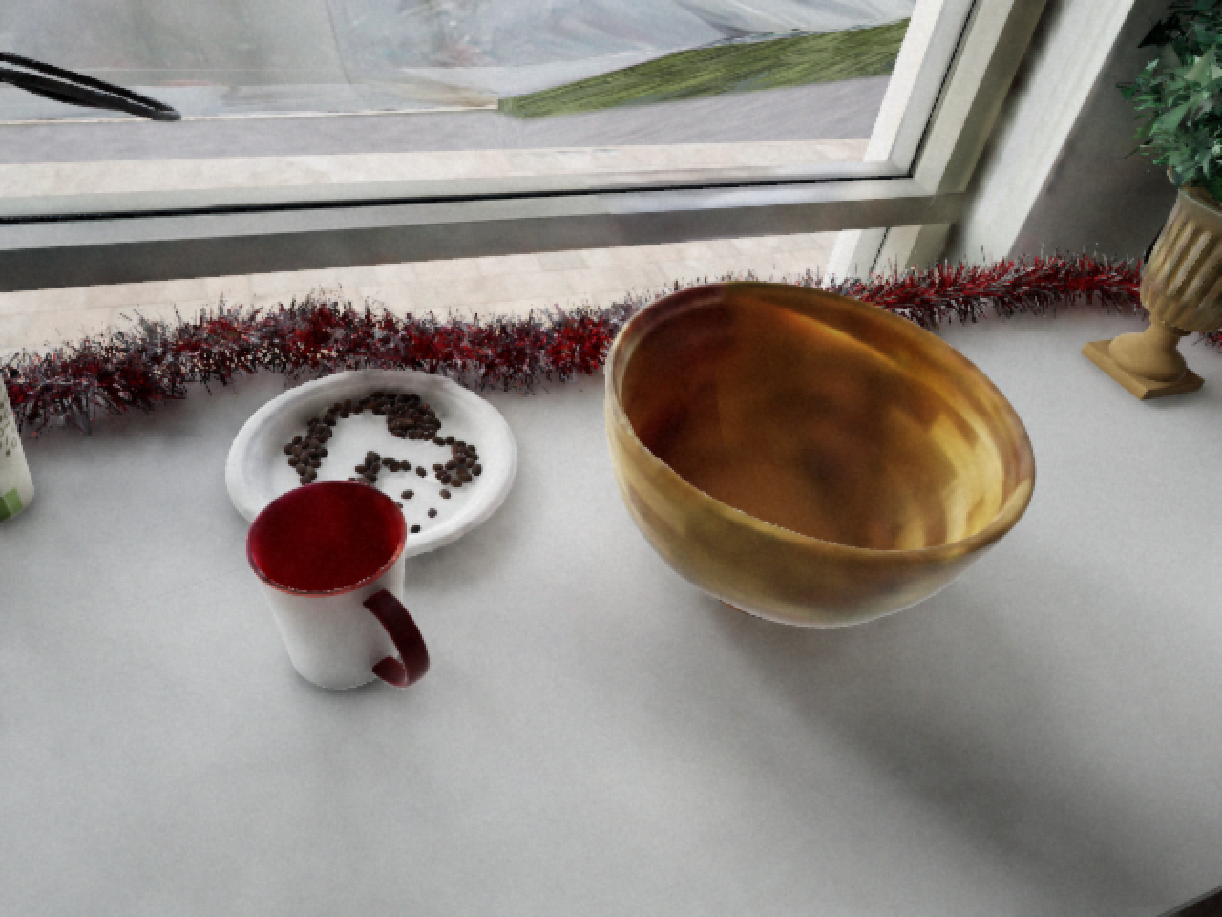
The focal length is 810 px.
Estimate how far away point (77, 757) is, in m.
0.466
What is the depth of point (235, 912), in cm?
41.8
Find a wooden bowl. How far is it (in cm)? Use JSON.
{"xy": [787, 516], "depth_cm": 66.2}
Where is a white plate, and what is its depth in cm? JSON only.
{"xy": [478, 465], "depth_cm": 66.8}
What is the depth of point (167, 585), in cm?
55.7
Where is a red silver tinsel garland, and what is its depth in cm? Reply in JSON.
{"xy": [86, 377], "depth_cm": 65.7}
